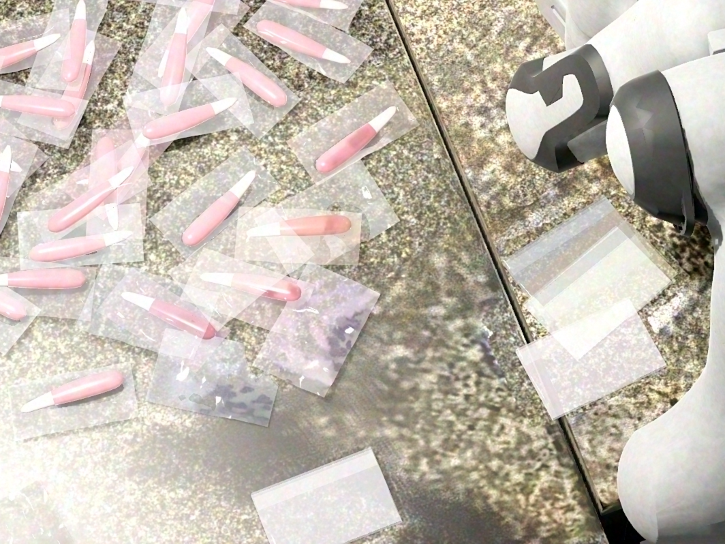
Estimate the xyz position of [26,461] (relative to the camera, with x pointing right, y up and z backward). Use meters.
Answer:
(-0.312, -0.176, -2.705)

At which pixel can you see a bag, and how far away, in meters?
(253, 258), 2.743 meters

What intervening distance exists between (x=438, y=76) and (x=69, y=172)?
0.370 metres

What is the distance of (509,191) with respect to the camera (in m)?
2.789

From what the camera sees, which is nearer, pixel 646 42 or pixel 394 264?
pixel 646 42

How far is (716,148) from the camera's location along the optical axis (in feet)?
6.820

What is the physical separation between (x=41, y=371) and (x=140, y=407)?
101 mm

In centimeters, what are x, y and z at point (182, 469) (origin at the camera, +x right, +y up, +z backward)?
(-16.6, -18.3, -269.6)

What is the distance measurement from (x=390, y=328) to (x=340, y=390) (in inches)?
3.05

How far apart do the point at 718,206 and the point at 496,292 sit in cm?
66.9

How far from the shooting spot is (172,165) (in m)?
2.811

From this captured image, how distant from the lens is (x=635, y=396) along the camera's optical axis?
2.707 meters

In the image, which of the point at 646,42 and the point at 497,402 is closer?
the point at 646,42

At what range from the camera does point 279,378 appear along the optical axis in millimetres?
2726

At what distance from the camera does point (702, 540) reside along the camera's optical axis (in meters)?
2.290

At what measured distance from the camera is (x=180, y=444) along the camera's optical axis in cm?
270.5

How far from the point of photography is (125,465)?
2.699m

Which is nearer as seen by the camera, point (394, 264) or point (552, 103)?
point (552, 103)
